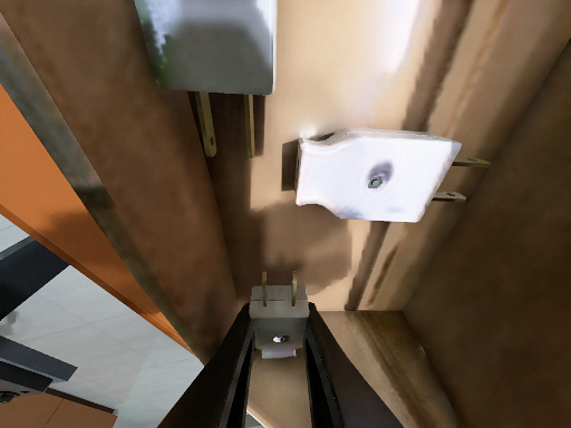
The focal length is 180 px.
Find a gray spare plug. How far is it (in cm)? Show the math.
Location: (277, 293)
Edge pixels: (252, 288), (305, 288)
Apparent size = 305 - 252 = 53 px
Actual size: about 2.6 cm
Depth = focal length * actual size / apparent size = 180 * 2.6 / 53 = 8.8 cm
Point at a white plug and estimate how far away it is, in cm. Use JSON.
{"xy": [349, 129], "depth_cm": 5.8}
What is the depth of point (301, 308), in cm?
8.3
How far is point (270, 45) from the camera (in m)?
0.039
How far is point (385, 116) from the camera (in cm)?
6.1
